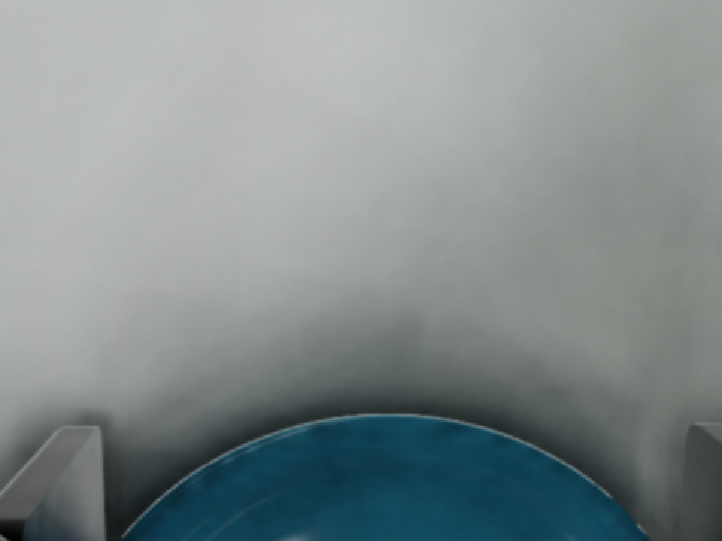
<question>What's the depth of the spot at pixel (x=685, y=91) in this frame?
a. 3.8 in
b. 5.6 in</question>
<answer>b</answer>
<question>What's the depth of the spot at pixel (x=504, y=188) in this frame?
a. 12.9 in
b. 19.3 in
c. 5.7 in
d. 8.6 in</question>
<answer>c</answer>
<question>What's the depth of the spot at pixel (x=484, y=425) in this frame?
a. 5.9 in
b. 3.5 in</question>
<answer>a</answer>
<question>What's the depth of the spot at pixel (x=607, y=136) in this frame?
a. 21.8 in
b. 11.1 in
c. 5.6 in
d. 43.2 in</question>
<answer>c</answer>
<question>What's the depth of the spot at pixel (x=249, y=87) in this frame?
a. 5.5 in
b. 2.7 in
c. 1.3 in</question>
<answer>a</answer>
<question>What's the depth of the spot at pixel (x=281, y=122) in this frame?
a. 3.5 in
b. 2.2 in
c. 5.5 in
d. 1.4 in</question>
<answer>c</answer>
